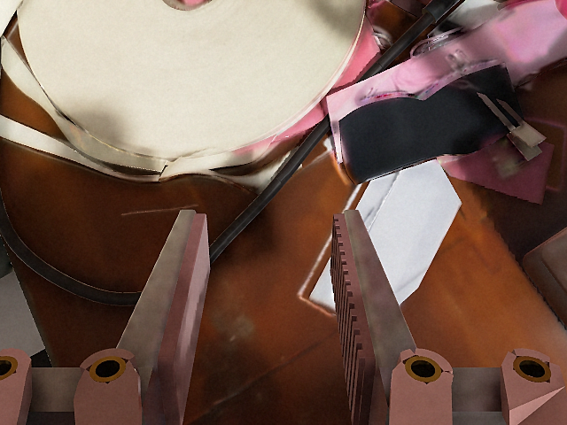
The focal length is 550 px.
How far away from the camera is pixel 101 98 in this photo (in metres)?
0.258

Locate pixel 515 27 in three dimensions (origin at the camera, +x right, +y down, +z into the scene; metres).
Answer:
(0.110, -0.088, 0.265)

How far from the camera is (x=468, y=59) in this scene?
0.863ft

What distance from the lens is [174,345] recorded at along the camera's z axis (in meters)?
0.107

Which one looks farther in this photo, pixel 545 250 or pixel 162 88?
pixel 162 88

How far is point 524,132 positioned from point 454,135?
0.030 meters

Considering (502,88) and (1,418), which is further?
(502,88)

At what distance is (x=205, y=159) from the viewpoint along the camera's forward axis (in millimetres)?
250

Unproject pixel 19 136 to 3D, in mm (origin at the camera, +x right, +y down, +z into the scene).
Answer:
(-125, -36, 261)

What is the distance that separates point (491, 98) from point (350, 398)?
0.186 metres

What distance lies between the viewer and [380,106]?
0.837ft

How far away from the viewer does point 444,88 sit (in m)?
0.259

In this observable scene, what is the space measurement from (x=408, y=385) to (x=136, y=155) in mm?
191

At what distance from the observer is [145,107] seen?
25.6cm

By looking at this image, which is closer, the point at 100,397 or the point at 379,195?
the point at 100,397

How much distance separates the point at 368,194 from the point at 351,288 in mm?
133

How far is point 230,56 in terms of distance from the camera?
0.260m

